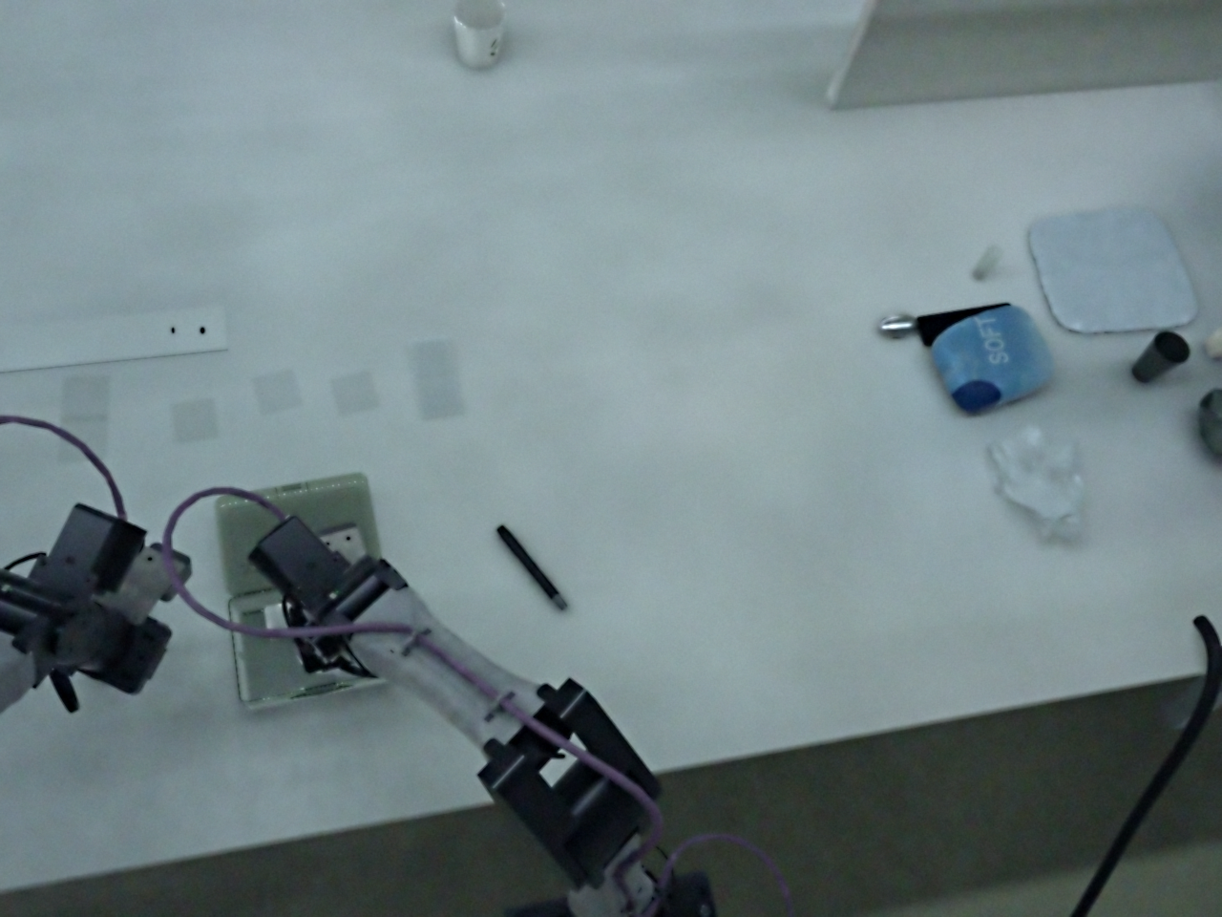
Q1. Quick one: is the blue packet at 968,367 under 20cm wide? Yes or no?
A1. yes

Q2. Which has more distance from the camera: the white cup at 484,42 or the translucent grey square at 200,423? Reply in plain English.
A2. The white cup is deeper.

